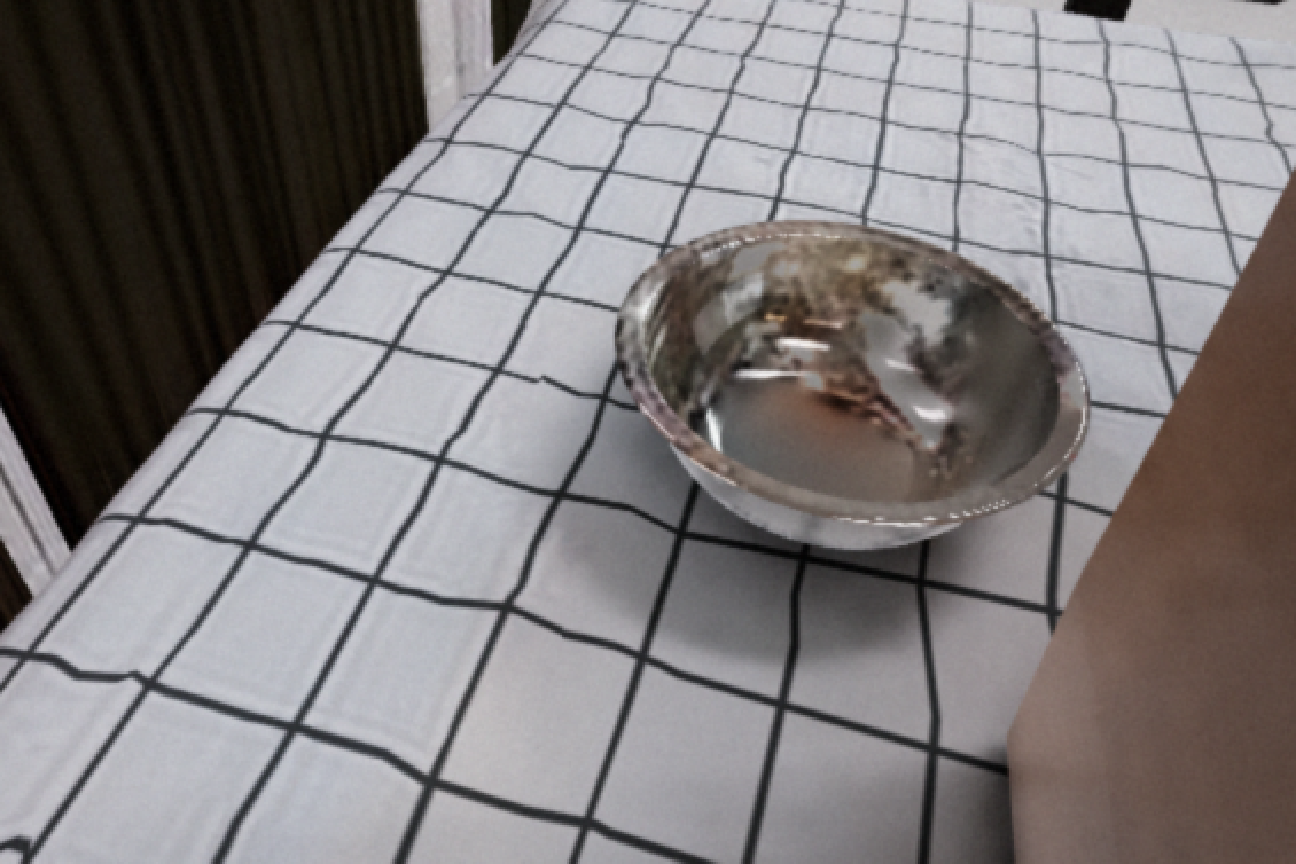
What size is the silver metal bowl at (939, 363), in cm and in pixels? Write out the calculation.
True size ≈ 13.1 cm
Edges: (624, 385), (1087, 385)
Size in the image = 1087 − 624 = 463 px
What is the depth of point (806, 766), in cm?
24.6
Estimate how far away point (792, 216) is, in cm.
42.8
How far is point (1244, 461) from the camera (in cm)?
14.7
